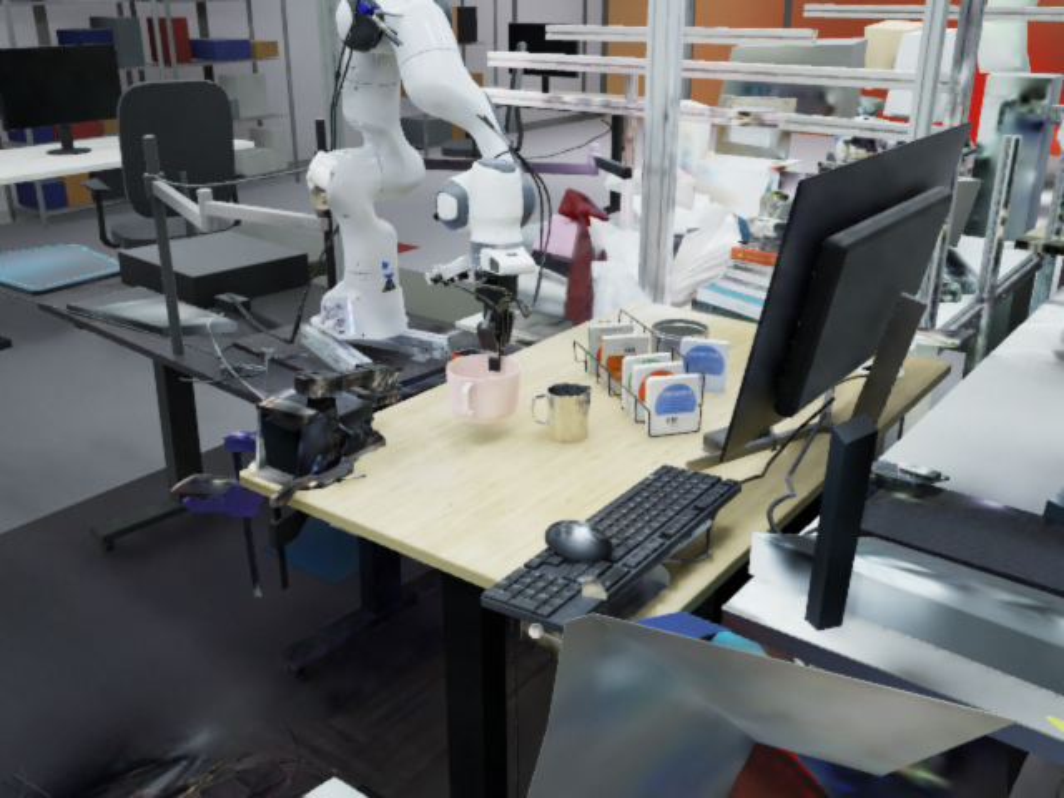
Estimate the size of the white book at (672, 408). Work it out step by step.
Actual span ≈ 10.4 cm
Edge pixels: (672, 375), (672, 433)
Span in the image = 433 − 375 = 58 px
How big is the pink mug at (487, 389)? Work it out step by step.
Actual span ≈ 12.2 cm
Edge pixels: (447, 389), (520, 389)
Span in the image = 520 − 447 = 73 px
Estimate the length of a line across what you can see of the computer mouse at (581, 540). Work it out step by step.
Actual span ≈ 8.8 cm
Edge pixels: (545, 532), (613, 548)
Span in the image = √((613 − 545)² + (548 − 532)²) = 70 px
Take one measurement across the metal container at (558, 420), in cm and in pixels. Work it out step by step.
Actual span ≈ 10.8 cm
Edge pixels: (557, 442), (562, 382)
Span in the image = √((562 − 557)² + (442 − 382)²) = 60 px
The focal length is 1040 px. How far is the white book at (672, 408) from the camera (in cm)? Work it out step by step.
Depth = focal length × actual span / span in the image = 1040 × 10.4 / 58 = 186.5 cm
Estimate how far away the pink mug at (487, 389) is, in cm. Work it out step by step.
Depth = focal length × actual span / span in the image = 1040 × 12.2 / 73 = 173.8 cm
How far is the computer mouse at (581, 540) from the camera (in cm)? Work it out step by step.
Depth = focal length × actual span / span in the image = 1040 × 8.8 / 70 = 130.7 cm
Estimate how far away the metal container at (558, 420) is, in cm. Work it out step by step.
Depth = focal length × actual span / span in the image = 1040 × 10.8 / 60 = 187.2 cm
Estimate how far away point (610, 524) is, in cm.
134.9
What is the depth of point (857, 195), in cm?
150.3
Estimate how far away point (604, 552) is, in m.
1.251
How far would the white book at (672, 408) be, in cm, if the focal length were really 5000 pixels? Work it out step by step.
Depth = focal length × actual span / span in the image = 5000 × 10.4 / 58 = 896.6 cm
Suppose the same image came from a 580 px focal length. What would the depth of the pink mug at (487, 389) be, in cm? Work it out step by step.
Depth = focal length × actual span / span in the image = 580 × 12.2 / 73 = 96.9 cm
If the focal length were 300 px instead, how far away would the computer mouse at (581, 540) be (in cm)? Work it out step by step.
Depth = focal length × actual span / span in the image = 300 × 8.8 / 70 = 37.7 cm
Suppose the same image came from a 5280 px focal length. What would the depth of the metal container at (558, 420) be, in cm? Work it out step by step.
Depth = focal length × actual span / span in the image = 5280 × 10.8 / 60 = 950.4 cm
